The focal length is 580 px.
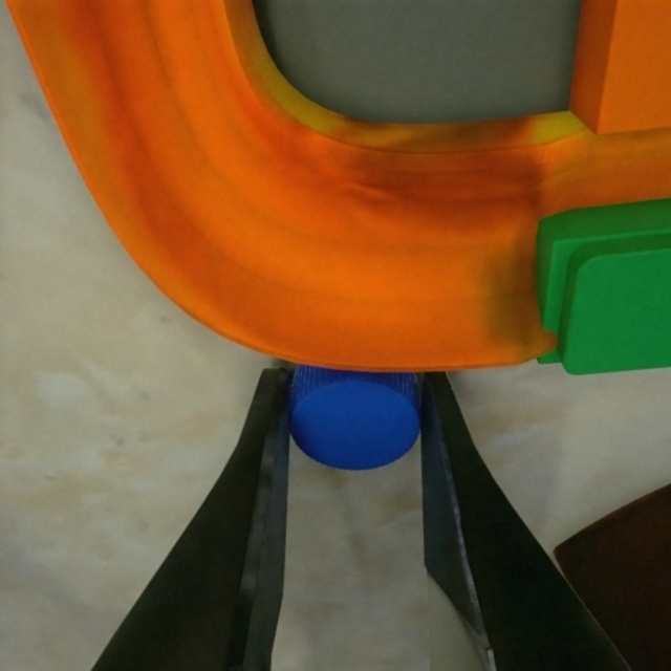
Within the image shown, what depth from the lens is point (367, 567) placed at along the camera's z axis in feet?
0.650

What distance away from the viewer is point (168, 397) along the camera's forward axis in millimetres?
149

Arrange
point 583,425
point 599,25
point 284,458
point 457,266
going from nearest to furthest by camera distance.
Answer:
point 599,25 < point 457,266 < point 284,458 < point 583,425

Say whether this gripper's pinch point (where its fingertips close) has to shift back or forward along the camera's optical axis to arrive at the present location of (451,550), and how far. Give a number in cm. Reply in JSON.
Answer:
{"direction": "back", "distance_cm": 3.9}

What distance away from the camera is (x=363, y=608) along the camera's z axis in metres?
0.215

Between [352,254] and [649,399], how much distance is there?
0.097 metres

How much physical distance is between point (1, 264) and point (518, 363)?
108 mm

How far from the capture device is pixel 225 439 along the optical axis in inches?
6.25

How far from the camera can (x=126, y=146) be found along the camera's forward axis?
0.084 metres

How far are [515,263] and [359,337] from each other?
0.030 meters

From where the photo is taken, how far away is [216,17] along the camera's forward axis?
0.073 metres

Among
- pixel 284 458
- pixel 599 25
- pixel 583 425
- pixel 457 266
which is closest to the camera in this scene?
pixel 599 25

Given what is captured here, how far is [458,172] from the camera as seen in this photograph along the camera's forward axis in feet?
0.278

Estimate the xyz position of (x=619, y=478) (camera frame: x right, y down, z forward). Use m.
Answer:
(0.083, 0.042, 0.169)

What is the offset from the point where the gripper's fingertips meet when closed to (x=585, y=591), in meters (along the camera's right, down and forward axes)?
(0.072, 0.059, 0.030)

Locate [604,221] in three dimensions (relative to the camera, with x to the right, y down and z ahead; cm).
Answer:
(4.4, -1.8, 9.4)

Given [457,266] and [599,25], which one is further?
[457,266]

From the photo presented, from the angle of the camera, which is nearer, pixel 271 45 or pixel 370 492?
pixel 271 45

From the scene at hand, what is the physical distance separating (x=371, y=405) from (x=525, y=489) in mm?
74

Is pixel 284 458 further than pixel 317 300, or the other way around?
pixel 284 458

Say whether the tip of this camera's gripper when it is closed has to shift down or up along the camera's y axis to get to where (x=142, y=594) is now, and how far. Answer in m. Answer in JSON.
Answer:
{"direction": "down", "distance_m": 0.022}

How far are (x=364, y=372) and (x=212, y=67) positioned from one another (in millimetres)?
67

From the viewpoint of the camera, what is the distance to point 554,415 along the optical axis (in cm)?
15.3

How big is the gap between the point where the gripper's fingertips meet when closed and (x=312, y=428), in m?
0.018

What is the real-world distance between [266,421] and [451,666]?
59 millimetres

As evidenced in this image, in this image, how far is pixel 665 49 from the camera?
77 millimetres

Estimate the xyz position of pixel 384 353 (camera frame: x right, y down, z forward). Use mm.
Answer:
(9, 3, 101)
